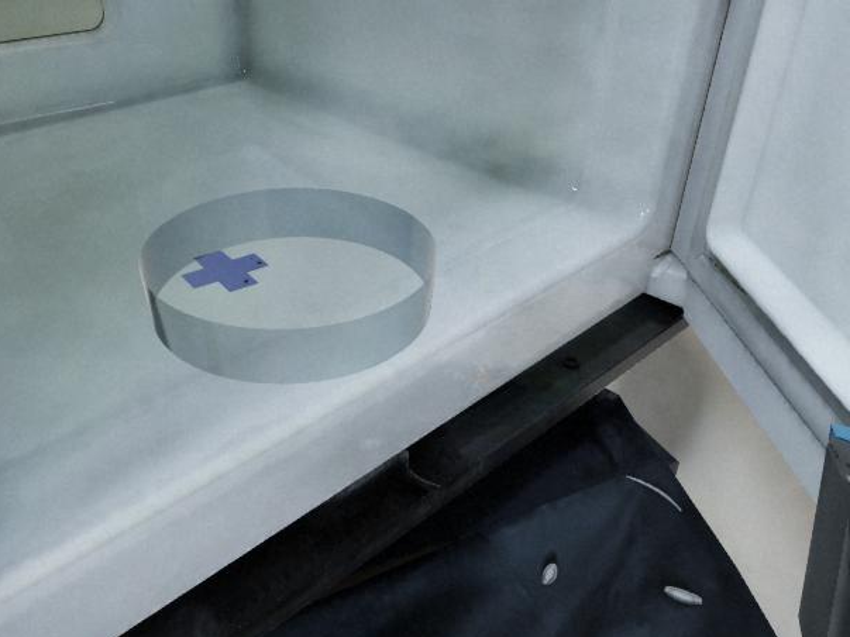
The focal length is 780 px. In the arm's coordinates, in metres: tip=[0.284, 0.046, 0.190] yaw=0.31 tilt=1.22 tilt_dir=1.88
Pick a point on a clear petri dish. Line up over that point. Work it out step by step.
Clear petri dish: pixel (233, 298)
Where the gripper would land: below the image
Offset right in the image ≈ -0.053 m
Offset up in the image ≈ 0.128 m
Image right, in the arm's axes = (cos(yaw), sin(yaw)) = (cos(0.31), sin(0.31)) = (0.952, 0.305)
Image up, in the arm's axes = (-sin(yaw), cos(yaw)) = (-0.305, 0.952)
Move = offset right * image right + offset up * image up = -0.053 * (0.952, 0.305) + 0.128 * (-0.305, 0.952) = (-0.089, 0.106) m
New position = tip + move = (0.284, 0.046) + (-0.089, 0.106) = (0.195, 0.152) m
Distance to move = sqrt((-0.089)^2 + 0.106^2) = 0.138 m
Lined up to begin with (within 0.02 m)? 0.138 >= 0.02, so no
